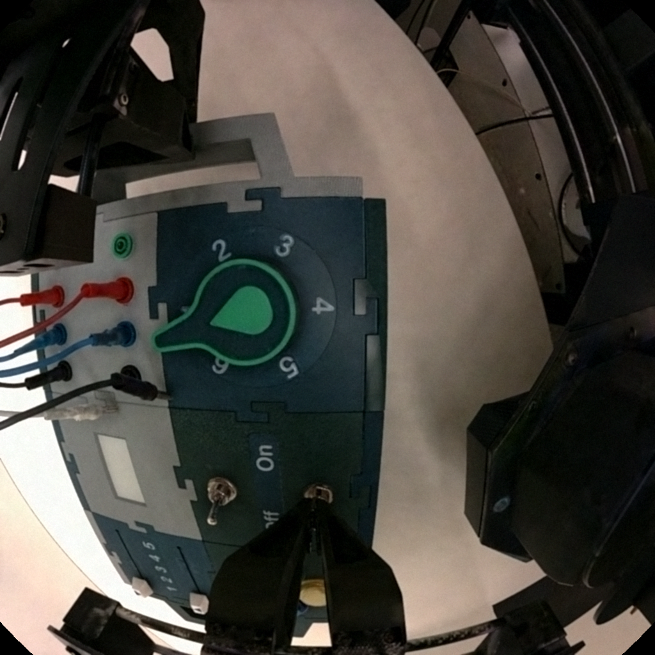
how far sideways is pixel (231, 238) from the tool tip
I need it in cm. left by 3.7 cm
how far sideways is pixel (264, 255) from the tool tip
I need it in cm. left by 2.2 cm
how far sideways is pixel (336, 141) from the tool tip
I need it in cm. right by 1.3 cm
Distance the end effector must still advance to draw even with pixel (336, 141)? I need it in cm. approximately 9.8 cm
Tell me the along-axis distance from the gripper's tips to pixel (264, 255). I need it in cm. approximately 1.6 cm
